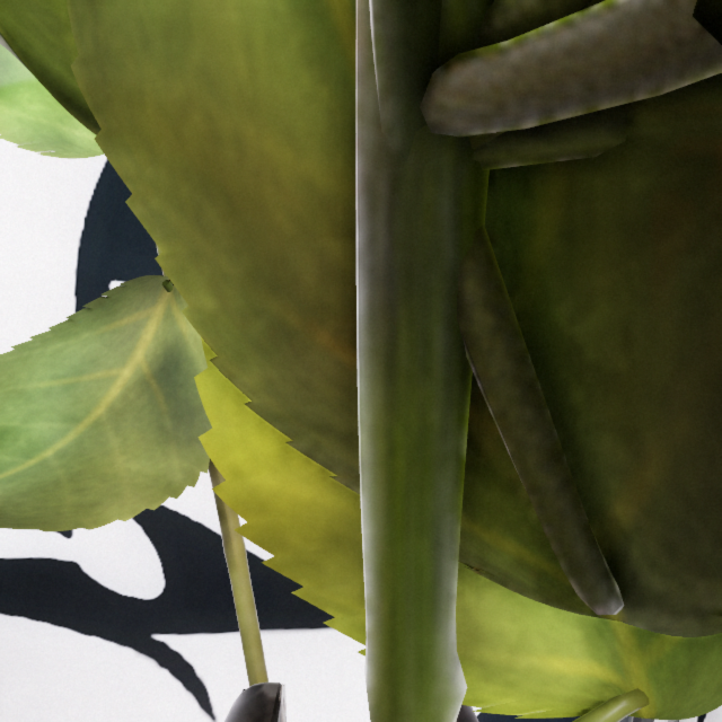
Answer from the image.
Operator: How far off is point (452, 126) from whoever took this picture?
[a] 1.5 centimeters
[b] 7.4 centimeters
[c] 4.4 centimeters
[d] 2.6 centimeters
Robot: [d] 2.6 centimeters
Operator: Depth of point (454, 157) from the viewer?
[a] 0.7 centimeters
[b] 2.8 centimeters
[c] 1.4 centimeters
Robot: [b] 2.8 centimeters
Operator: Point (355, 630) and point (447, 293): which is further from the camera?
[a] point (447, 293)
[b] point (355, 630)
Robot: [b] point (355, 630)
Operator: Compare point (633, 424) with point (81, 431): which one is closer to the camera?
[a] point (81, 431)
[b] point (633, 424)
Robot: [b] point (633, 424)
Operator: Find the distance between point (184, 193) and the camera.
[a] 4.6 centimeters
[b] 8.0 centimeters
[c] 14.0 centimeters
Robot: [a] 4.6 centimeters
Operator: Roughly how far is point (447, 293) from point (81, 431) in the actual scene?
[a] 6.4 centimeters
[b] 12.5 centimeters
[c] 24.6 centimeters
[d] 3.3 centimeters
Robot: [b] 12.5 centimeters
